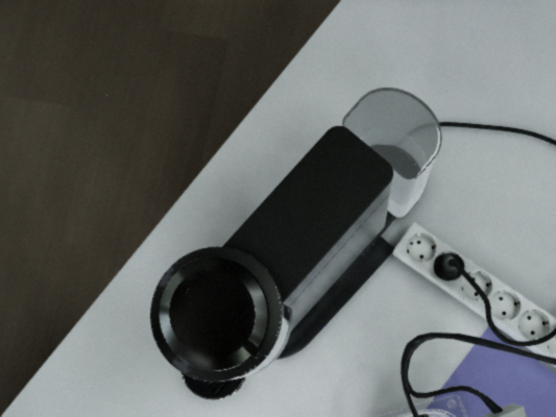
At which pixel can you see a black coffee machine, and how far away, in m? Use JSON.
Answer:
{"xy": [294, 244], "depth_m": 0.717}

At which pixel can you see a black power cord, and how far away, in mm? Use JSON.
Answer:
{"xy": [503, 339], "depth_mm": 861}

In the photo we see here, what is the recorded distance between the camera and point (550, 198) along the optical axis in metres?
0.990

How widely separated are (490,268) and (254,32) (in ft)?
3.596

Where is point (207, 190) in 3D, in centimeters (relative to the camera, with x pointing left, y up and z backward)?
(10.0, 2.6, -104.4)

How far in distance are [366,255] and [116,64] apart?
3.742ft

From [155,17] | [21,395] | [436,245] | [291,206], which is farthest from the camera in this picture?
[155,17]

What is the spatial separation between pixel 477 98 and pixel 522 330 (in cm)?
32.3

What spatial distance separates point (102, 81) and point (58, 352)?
1.031m

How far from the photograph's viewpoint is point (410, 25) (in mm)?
1058

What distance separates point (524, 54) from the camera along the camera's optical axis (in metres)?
1.032

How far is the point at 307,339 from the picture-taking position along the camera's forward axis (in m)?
0.978

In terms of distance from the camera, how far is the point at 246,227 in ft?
2.378

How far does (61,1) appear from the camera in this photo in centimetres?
195.4

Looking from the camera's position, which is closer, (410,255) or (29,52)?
(410,255)

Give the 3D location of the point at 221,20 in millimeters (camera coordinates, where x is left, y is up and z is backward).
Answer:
(144, 483, -1895)

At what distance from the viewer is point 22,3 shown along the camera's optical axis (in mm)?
1965

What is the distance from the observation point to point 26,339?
1.789 metres

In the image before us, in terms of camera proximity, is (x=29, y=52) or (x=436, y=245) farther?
(x=29, y=52)
